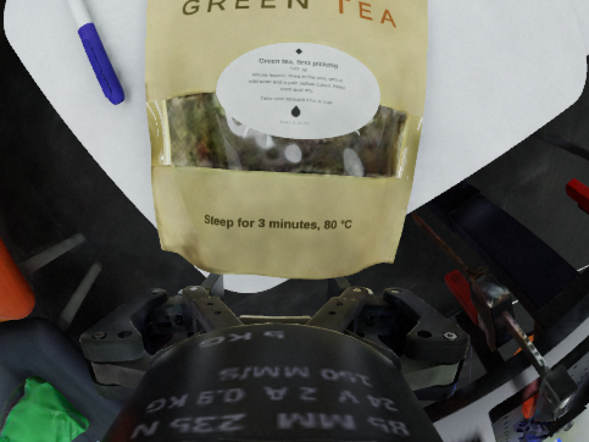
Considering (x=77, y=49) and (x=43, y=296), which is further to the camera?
(x=43, y=296)

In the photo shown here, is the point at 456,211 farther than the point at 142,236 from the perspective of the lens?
No

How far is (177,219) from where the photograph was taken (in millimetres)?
159

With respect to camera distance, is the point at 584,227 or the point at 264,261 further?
the point at 584,227

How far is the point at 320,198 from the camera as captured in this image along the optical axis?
146 millimetres

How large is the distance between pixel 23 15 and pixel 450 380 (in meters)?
0.350

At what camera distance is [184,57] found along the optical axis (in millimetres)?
131

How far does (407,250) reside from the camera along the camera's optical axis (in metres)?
0.995

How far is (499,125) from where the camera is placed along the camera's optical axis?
6.84 inches

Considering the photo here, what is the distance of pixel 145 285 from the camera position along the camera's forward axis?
1022 millimetres

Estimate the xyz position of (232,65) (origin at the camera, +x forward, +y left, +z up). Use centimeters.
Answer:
(12.9, 3.0, 7.8)

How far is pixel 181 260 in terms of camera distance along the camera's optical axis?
97.3 centimetres

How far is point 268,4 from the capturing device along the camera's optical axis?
12.4cm

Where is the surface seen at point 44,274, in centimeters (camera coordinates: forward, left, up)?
(99.4, 116.2, -25.2)

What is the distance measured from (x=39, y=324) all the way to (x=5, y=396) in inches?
22.54

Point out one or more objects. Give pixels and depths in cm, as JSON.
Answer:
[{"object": "tan tea pouch", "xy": [326, 164], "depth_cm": 14.2}, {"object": "green bag", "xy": [42, 431], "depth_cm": 57.2}]

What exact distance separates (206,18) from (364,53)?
86 mm

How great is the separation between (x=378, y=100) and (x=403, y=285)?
3.441 ft
